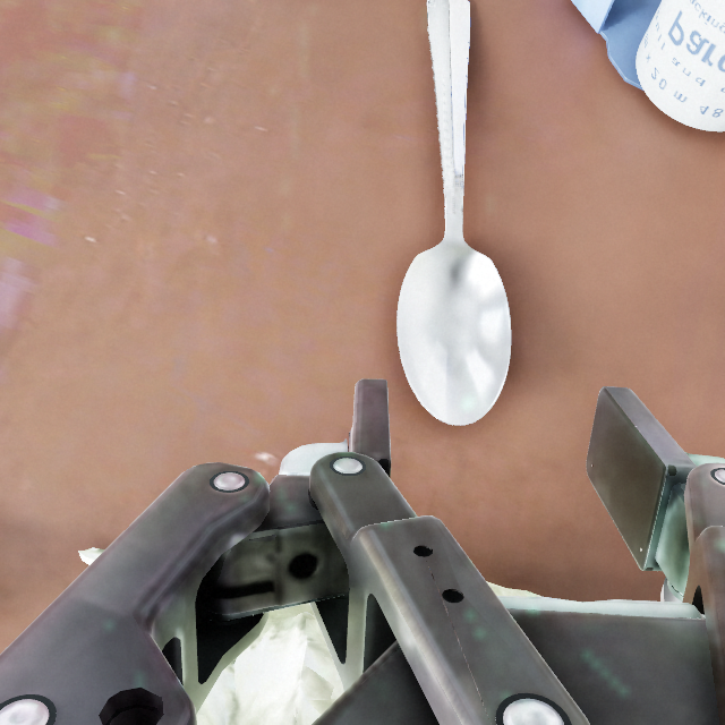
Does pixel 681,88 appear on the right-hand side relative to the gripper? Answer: yes
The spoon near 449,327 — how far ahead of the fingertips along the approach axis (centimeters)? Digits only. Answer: 6.3
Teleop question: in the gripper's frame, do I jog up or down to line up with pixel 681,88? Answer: up
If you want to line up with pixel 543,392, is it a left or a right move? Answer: right
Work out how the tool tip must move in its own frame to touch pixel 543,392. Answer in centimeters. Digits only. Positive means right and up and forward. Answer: 2.6, -1.8, 5.2
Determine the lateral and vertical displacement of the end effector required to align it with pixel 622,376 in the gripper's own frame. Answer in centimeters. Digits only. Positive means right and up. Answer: 5.0, -1.5
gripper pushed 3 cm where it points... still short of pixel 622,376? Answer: yes
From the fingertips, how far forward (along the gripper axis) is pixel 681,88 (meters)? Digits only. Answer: 0.107
